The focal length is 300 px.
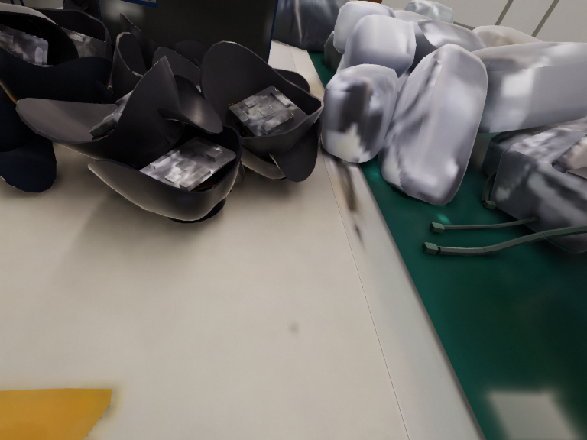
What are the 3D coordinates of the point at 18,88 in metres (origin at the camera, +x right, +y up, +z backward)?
(-0.194, 0.093, -0.215)

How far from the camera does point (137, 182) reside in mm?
159

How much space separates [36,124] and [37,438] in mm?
161

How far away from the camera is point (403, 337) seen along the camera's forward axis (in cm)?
18.4

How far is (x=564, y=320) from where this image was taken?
0.776 ft

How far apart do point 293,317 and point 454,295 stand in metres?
0.132

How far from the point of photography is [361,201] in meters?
0.285

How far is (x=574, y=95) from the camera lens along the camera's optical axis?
1.121 ft

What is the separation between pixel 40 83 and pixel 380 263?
27.9 centimetres

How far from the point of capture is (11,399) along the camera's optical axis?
0.119 meters

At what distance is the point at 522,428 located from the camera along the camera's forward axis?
0.165 m

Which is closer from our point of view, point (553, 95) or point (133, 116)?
point (133, 116)

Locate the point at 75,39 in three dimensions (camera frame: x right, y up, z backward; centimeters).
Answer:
(-21.4, 17.7, -29.8)

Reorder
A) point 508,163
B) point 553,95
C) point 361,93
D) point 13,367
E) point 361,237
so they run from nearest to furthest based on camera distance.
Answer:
point 13,367
point 361,237
point 361,93
point 508,163
point 553,95

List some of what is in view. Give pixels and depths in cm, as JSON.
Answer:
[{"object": "whitish rounded block", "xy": [349, 132], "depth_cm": 30.9}]

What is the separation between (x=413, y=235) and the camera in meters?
0.274

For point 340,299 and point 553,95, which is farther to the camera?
point 553,95

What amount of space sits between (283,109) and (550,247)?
30.7 cm
